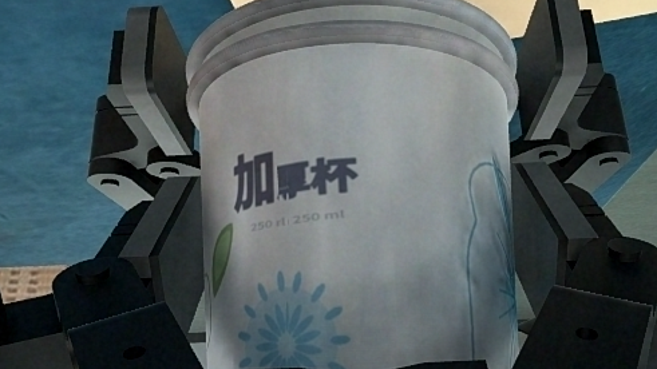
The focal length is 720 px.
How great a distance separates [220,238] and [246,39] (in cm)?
3.5

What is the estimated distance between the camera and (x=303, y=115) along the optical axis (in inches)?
4.77

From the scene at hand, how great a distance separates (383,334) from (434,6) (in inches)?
2.31

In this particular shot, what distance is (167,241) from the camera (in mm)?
125

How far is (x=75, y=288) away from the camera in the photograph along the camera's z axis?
4.29 inches

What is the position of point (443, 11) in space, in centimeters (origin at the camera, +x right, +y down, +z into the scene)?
(2.1, -3.2, 12.9)

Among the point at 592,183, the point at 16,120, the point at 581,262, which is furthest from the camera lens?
the point at 16,120

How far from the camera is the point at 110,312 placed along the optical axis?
0.336 ft

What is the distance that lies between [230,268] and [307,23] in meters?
0.044

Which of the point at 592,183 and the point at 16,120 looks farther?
the point at 16,120

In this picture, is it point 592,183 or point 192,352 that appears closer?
point 192,352

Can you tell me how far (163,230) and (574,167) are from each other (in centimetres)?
12.4

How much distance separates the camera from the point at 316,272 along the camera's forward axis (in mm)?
114

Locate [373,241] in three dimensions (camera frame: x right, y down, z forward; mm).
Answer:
(7, 9, 114)

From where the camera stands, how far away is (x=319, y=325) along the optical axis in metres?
0.112

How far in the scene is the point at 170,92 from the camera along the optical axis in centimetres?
16.7

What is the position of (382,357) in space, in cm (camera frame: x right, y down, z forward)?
(0.8, 2.6, 11.0)

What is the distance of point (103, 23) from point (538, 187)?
29.5 cm

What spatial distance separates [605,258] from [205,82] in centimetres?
7.7

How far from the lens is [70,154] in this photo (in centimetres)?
53.0

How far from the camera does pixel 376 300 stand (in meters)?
0.112

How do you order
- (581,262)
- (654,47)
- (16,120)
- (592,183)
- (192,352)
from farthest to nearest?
(16,120) → (654,47) → (592,183) → (581,262) → (192,352)

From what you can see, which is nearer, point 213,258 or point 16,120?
point 213,258
